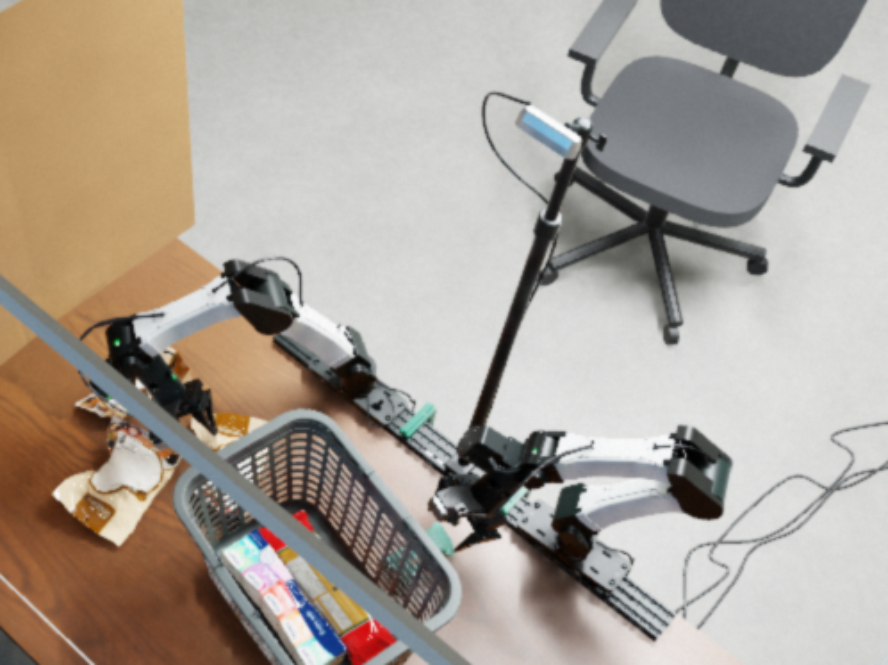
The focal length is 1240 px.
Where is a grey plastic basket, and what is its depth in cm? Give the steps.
Position in the image: (254, 444)
Endpoints: (262, 426), (461, 591)
Size in the image = √((461 − 262)² + (591 − 426)²) = 259 px
Physical size ≈ 41.6 cm
Distance from the camera = focal length × physical size / size in the image = 1240 × 41.6 / 259 = 199.2 cm
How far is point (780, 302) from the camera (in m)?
3.426
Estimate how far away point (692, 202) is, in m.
2.992
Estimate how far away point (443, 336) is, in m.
3.365
